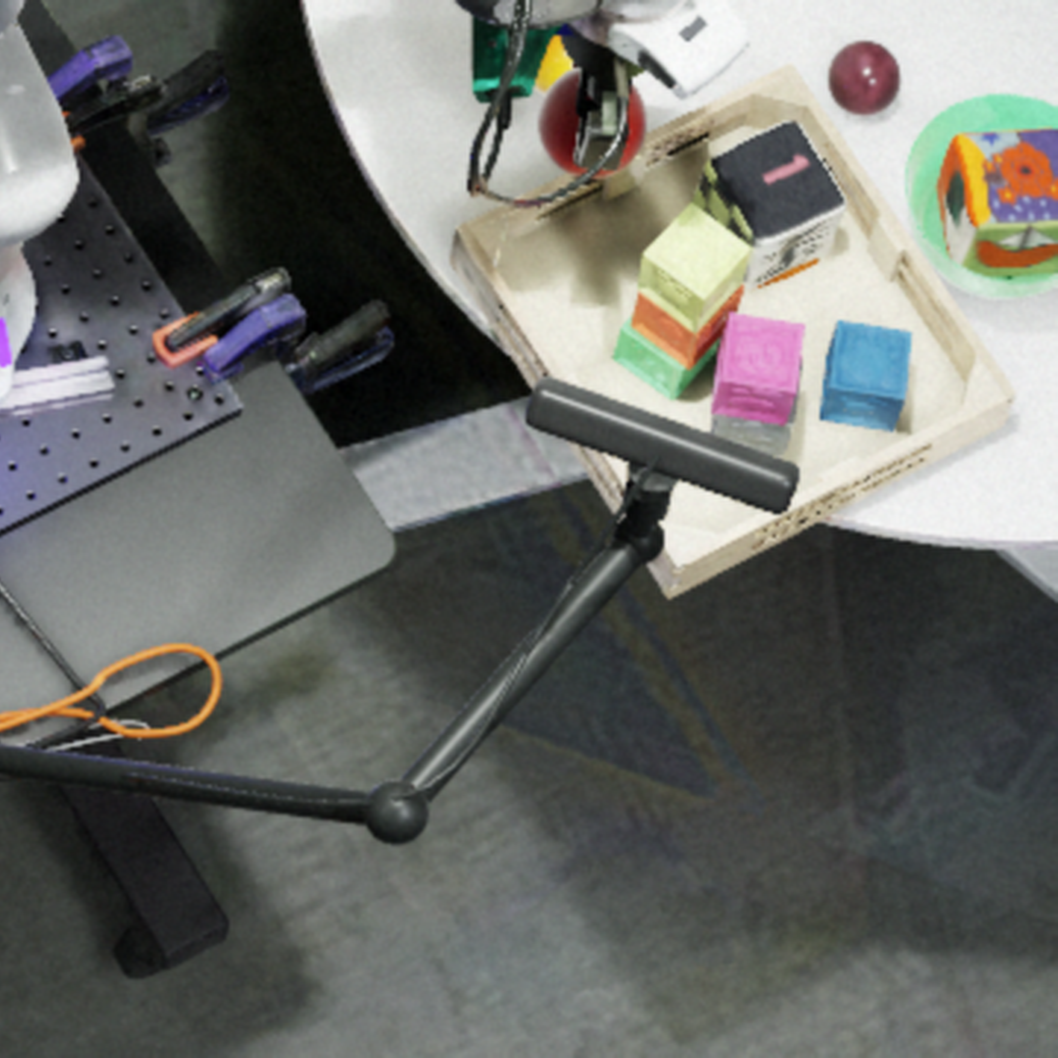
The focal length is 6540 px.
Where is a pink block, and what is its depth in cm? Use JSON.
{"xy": [747, 342], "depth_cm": 452.8}
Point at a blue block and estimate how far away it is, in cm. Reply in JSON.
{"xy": [871, 386], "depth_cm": 457.8}
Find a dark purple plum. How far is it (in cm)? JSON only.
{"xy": [862, 77], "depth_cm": 469.2}
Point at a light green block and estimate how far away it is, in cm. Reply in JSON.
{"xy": [677, 274], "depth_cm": 448.5}
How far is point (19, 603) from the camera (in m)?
4.518
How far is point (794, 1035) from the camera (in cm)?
522.6
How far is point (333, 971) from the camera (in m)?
5.227
